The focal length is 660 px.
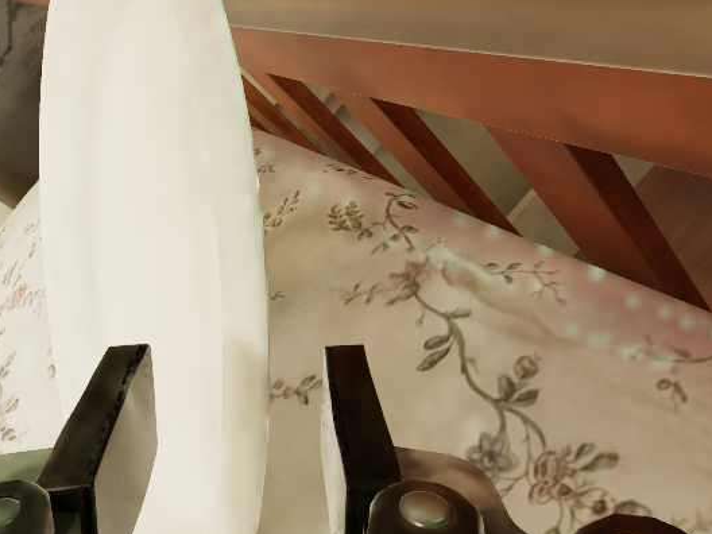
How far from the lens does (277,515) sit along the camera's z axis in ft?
0.697

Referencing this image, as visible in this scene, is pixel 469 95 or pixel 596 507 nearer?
pixel 596 507

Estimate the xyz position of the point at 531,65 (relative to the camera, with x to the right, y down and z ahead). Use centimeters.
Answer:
(4.2, -5.0, 16.9)

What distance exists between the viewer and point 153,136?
21.8cm

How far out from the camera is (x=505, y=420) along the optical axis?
0.197 metres

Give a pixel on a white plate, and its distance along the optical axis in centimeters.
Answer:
[142,252], 23.9 centimeters

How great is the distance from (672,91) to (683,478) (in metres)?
0.088

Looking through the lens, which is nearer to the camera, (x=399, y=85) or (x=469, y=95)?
(x=469, y=95)

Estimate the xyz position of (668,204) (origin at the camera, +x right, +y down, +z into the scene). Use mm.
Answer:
(490, -103, 1125)

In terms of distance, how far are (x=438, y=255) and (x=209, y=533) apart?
134 mm

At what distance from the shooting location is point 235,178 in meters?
0.125

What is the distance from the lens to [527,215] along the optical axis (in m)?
1.082

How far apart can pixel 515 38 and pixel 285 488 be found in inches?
6.55

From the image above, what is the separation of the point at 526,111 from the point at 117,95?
0.155 meters

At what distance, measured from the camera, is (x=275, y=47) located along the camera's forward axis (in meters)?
0.296

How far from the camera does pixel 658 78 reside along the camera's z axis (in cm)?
14.3

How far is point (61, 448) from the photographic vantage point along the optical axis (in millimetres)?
79

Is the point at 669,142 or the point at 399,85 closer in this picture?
the point at 669,142
